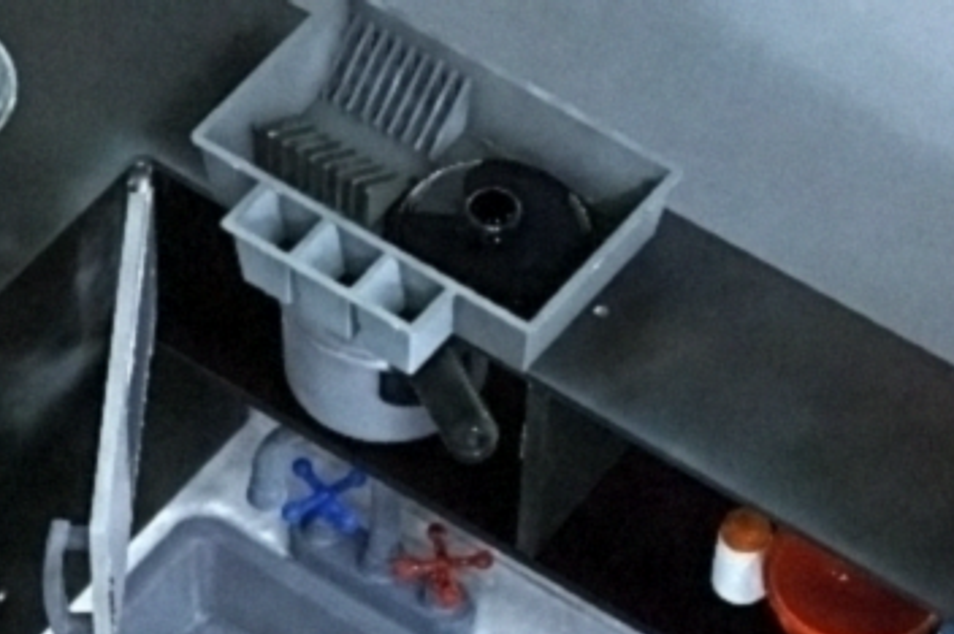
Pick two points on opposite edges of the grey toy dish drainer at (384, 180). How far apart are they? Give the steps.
Real span ≈ 23.9 cm
Endpoints: (230, 94), (592, 297)
Span in pixels = √((592 - 230)² + (297 - 94)²) = 415 px
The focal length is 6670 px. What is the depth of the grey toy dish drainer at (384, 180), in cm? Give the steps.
Distance = focal length · real span / span in pixels = 6670 · 23.9 / 415 = 384.1 cm
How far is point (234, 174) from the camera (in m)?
3.730
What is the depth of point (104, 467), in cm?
366.6
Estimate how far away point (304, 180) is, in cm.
377.3
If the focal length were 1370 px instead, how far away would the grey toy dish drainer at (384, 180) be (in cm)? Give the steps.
Distance = focal length · real span / span in pixels = 1370 · 23.9 / 415 = 78.9 cm
